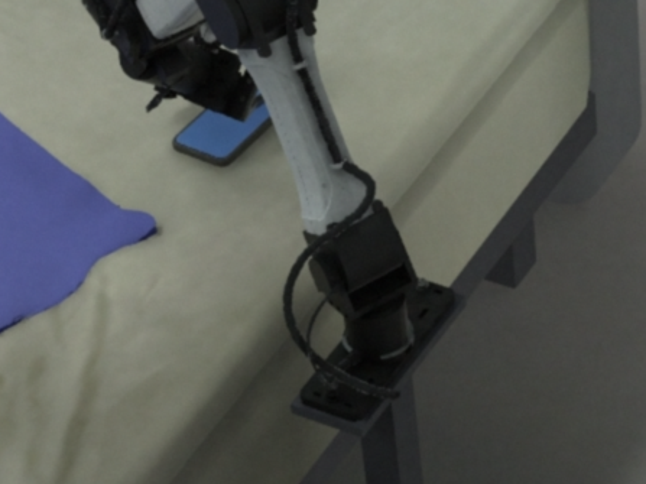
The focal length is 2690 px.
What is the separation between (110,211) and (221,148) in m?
0.147

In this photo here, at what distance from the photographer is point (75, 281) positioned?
9.127 feet

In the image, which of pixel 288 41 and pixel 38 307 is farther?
pixel 38 307

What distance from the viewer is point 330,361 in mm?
2634

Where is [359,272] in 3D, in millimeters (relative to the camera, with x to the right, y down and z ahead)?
(34, 29, 2565)

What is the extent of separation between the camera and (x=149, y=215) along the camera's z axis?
283.4 centimetres

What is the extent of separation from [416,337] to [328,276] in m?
0.135

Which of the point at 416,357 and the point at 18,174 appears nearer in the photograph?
the point at 416,357

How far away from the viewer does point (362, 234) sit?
2.561m

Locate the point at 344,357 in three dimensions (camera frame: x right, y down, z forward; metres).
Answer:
(0.021, 0.113, 2.637)

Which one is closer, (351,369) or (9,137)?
(351,369)

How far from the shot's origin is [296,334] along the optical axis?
2546 millimetres

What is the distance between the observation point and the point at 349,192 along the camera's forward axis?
8.386 feet

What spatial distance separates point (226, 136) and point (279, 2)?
0.444 m

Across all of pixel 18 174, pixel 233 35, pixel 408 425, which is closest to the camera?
pixel 233 35

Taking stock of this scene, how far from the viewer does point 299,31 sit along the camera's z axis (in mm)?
2519

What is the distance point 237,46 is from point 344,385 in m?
0.351

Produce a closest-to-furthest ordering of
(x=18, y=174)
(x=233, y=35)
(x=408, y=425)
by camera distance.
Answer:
1. (x=233, y=35)
2. (x=408, y=425)
3. (x=18, y=174)

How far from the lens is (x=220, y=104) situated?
2873 mm

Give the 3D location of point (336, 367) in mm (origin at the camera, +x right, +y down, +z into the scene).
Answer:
(12, 120, 2565)

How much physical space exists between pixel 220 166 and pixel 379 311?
382 mm

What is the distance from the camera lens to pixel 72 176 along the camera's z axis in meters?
2.911

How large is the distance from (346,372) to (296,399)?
2.17 inches
